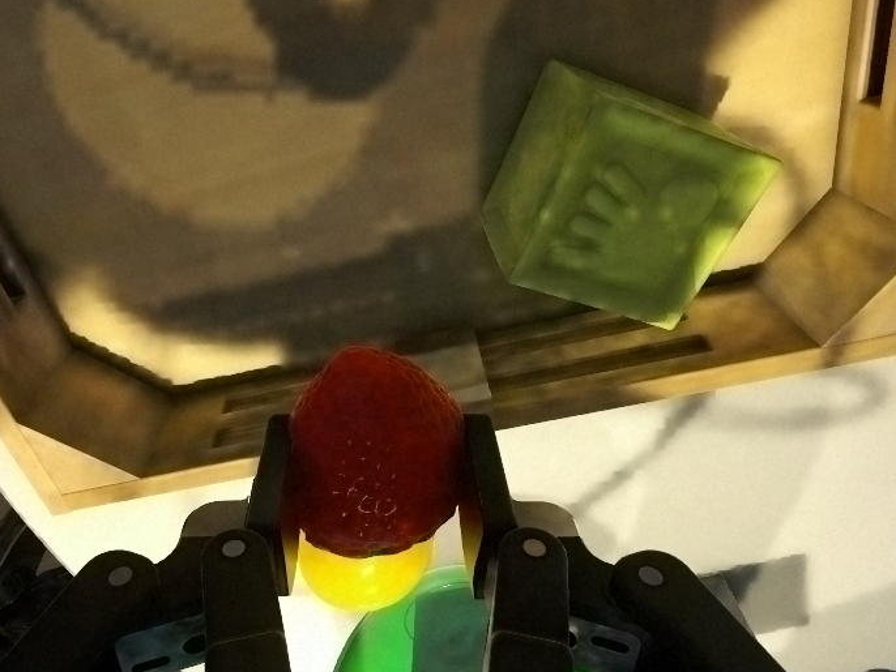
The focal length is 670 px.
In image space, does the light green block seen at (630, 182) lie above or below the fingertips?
The light green block seen at (630, 182) appears above the fingertips in the camera image.

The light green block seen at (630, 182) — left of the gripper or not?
no

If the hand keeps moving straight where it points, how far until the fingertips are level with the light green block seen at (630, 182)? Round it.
0.04 meters or so.

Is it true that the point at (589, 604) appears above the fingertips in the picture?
No.

